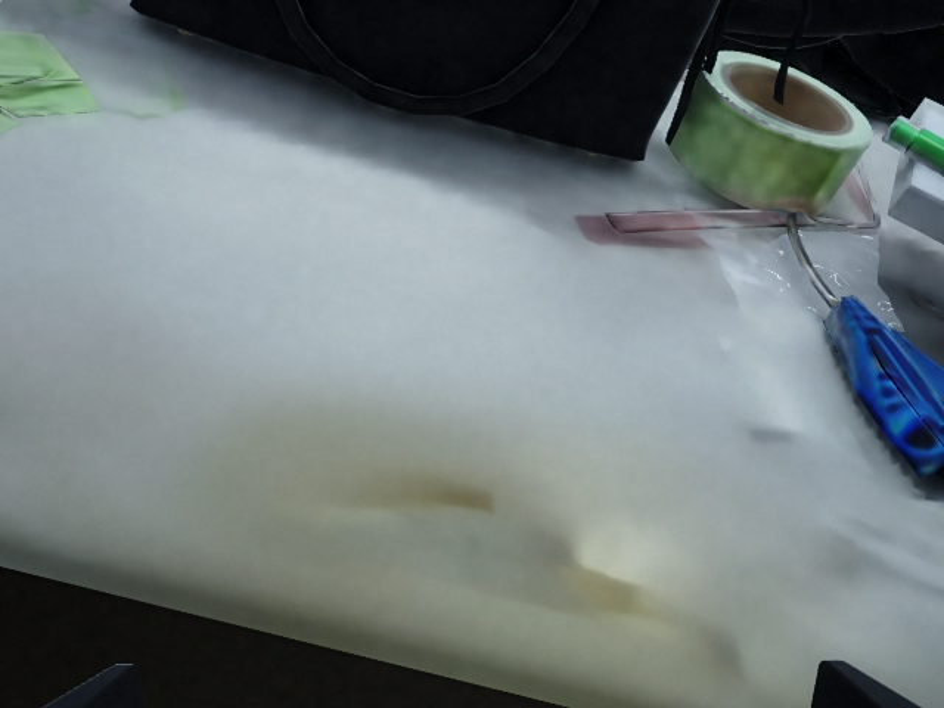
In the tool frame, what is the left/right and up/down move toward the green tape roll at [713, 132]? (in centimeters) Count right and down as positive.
13.6, -3.5
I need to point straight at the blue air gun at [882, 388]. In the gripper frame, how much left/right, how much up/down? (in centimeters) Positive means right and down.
18.0, 6.1
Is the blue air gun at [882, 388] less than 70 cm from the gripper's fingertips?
yes
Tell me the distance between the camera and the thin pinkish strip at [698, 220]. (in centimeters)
44.9
